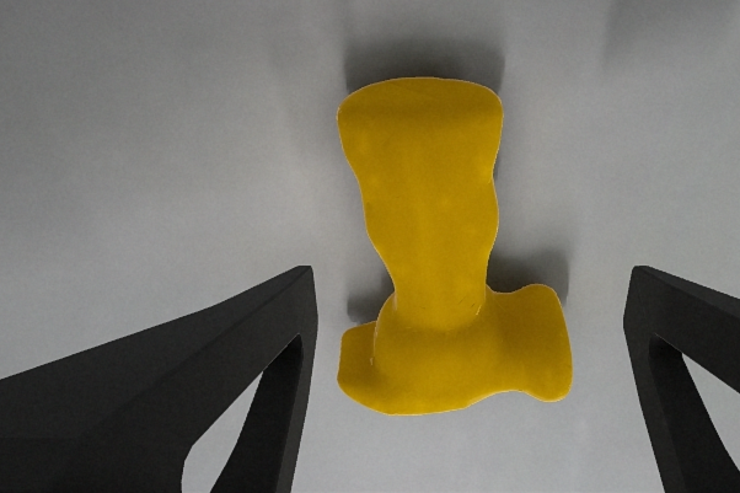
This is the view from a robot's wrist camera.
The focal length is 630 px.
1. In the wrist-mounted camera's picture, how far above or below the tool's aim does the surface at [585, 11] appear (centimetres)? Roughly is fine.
4 up
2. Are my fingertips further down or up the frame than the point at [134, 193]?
down
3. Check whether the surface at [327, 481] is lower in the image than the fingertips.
yes
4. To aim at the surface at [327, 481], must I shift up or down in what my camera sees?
down
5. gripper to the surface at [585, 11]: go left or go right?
right
